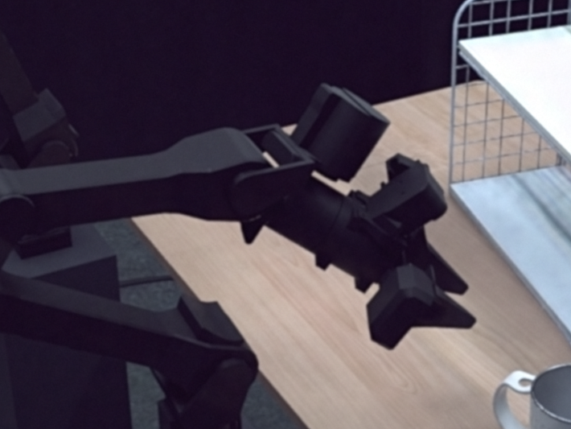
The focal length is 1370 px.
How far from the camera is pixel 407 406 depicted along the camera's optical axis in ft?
4.32

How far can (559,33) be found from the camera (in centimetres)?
158.6

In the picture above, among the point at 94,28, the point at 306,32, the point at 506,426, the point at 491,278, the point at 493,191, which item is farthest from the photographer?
the point at 306,32

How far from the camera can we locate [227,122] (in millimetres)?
3061

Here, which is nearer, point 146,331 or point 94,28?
point 146,331

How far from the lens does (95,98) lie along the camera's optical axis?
2.87 m

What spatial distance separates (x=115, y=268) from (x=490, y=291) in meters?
0.43

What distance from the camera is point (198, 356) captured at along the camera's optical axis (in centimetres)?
114.0

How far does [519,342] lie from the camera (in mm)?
1405

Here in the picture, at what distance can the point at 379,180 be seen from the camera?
1.71 metres

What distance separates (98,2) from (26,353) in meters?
1.32

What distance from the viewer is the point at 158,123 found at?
2.97 meters

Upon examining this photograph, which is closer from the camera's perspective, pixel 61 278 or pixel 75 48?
pixel 61 278

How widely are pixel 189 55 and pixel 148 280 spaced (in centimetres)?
50.7

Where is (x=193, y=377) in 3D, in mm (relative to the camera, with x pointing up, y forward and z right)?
(-136, 1146, -77)

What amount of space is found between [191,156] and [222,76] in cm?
193.1

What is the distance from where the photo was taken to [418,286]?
1.09 m

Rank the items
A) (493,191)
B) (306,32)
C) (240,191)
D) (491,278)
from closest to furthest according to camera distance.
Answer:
(240,191)
(491,278)
(493,191)
(306,32)

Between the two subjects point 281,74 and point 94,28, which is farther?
point 281,74

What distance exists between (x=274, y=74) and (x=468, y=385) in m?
1.79

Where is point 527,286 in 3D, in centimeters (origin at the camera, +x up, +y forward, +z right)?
(-7.9, 148.4, 26.3)

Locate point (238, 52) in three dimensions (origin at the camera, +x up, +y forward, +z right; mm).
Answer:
(352, 2985, -102)

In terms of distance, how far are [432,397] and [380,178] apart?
44.8 centimetres
